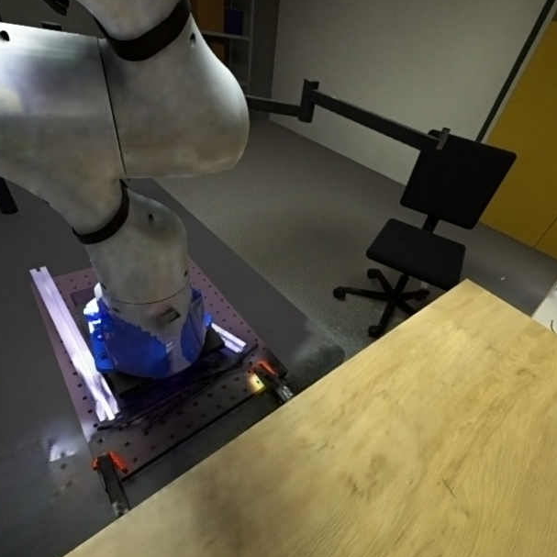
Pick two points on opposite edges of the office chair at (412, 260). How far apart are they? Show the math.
Actual size ≈ 111.6 cm
Edge pixels: (368, 332), (485, 144)
Apparent size = √((485 - 368)² + (332 - 144)²) = 221 px
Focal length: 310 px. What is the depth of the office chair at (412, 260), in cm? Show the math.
Depth = focal length × actual size / apparent size = 310 × 111.6 / 221 = 156.5 cm
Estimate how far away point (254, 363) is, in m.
0.555
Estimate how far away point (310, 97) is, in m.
0.768
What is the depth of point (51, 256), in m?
0.685
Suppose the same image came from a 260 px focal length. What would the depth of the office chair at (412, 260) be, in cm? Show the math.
Depth = focal length × actual size / apparent size = 260 × 111.6 / 221 = 131.3 cm
